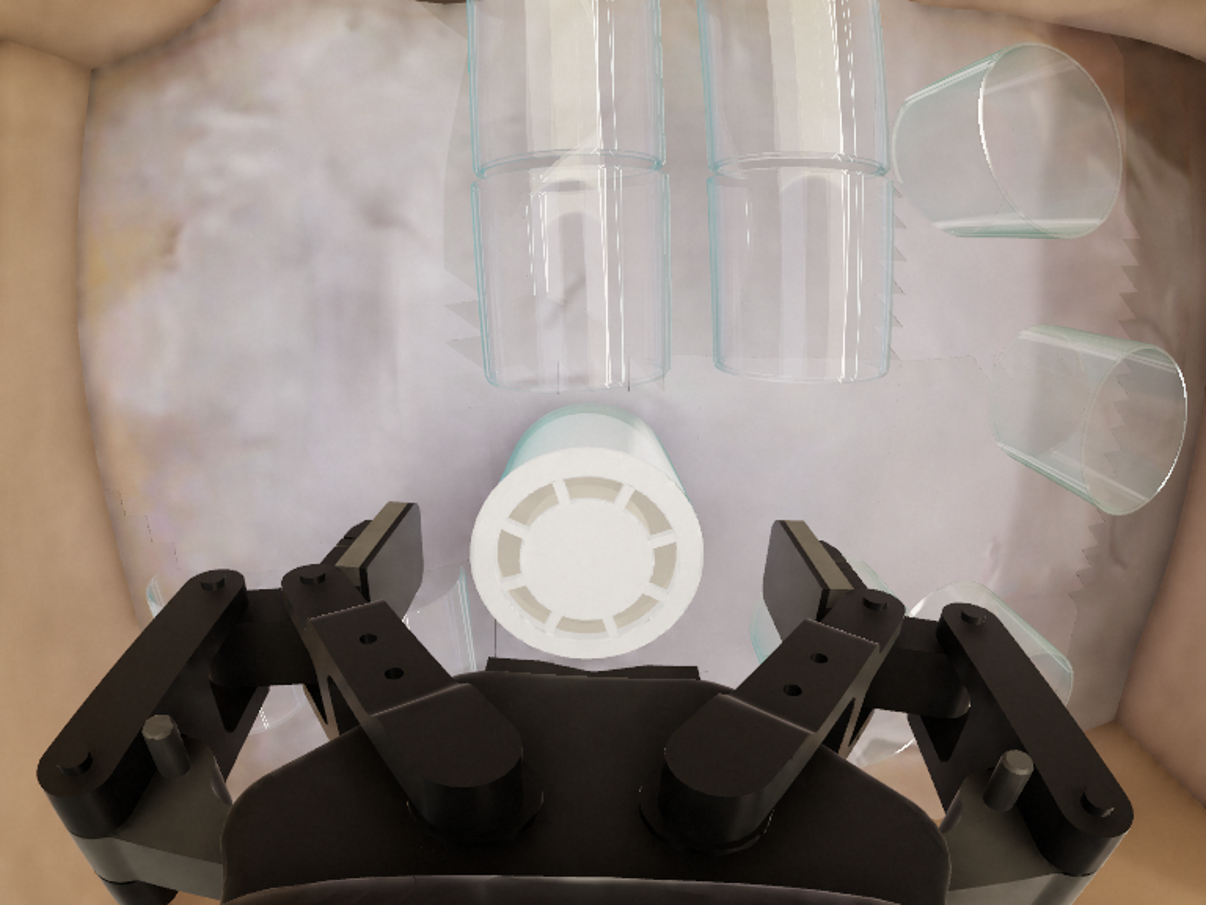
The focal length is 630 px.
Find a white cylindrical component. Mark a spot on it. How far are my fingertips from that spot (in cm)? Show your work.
Where the fingertips would meet: at (595, 540), depth ≈ 15.4 cm
White cylindrical component: at (605, 536), depth ≈ 14.8 cm
Forward = object depth - fingertip depth = 14.8 - 15.4 = -0.6 cm
Right of the fingertips ≈ 0.3 cm
Down from the fingertips ≈ -0.2 cm
Distance = sqrt(forward^2 + right^2 + down^2) = sqrt((-0.6)^2 + 0.3^2 + (-0.2)^2) = 0.7 cm
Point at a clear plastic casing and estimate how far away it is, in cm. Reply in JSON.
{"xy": [928, 139], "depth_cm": 14.8}
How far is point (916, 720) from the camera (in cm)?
10.1
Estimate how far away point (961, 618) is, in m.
0.097
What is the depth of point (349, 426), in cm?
19.0
